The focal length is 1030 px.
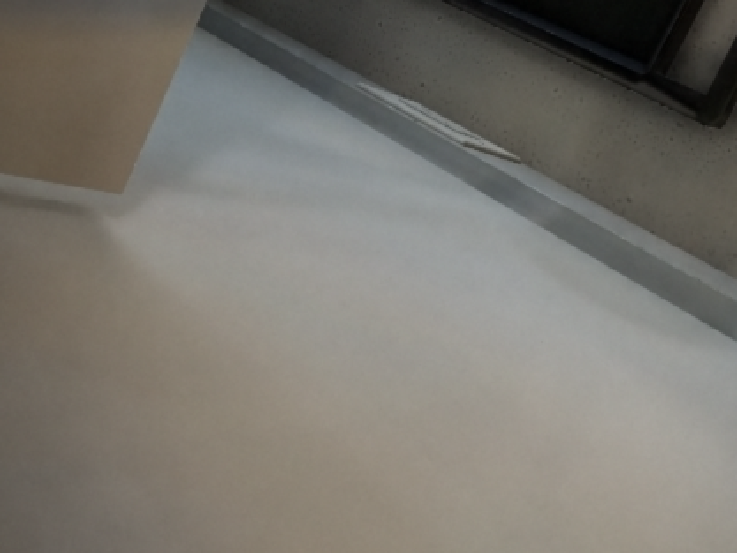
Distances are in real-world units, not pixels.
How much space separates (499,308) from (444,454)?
169 mm

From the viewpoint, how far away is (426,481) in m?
0.237

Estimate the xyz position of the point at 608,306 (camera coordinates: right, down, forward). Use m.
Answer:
(0.122, 0.015, 0.522)

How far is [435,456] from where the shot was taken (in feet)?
0.826

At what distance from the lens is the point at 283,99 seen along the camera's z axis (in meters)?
0.720

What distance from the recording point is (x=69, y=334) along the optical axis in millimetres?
229

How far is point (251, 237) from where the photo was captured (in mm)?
359

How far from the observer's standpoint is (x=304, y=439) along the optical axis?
0.757ft

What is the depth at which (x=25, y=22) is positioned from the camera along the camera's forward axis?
0.260 m

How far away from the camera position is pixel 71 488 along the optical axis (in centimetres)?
17.7

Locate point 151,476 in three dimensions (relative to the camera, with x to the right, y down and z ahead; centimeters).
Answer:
(-3.8, 3.4, 19.1)

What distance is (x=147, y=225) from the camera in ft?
1.059

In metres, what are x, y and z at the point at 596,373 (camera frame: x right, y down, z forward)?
(0.085, 0.036, 0.387)
